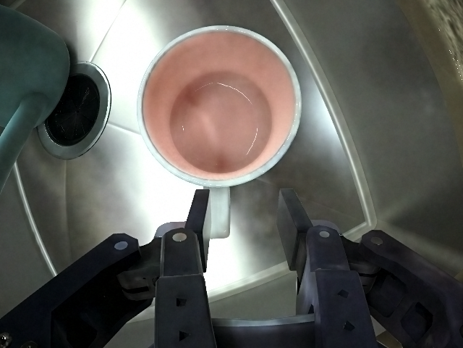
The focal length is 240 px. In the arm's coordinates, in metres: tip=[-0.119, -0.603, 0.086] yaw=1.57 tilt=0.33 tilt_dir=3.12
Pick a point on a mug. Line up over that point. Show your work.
Mug: pixel (194, 109)
Spot straight below the gripper: (237, 186)
Error right in the picture ≈ -0.041 m
Error up in the picture ≈ 0.073 m
Picture right, in the arm's axes = (cos(yaw), sin(yaw)) = (cos(1.57), sin(1.57)) = (0.001, 1.000)
Picture up, in the arm's axes = (-sin(yaw), cos(yaw)) = (-1.000, 0.001)
Move = error right · picture right + error up · picture up = -0.041 · (0.001, 1.000) + 0.073 · (-1.000, 0.001) = (-0.073, -0.041) m
Target = tip + move = (-0.119, -0.603) + (-0.073, -0.041) = (-0.192, -0.644) m
Length of the move = √((-0.073)² + (-0.041)²) = 0.084 m
Already lined up (within 0.02 m)? 0.084 ≥ 0.02, so no
